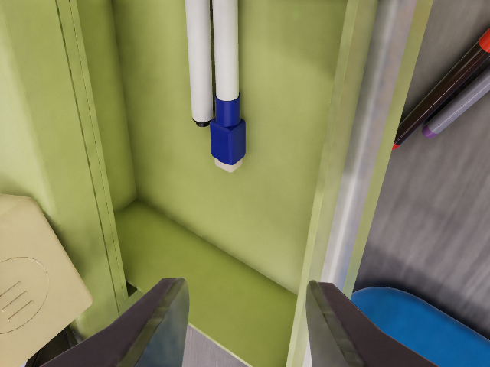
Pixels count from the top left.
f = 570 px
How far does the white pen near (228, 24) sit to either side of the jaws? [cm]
0.7 left
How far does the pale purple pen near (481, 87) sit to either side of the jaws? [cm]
11.3 right
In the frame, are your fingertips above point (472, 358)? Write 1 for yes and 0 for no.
1
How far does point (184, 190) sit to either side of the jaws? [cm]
3.6 left
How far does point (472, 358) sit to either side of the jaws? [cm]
14.0 right
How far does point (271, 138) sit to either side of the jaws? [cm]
1.1 right
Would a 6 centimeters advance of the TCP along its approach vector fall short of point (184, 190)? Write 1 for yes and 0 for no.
1
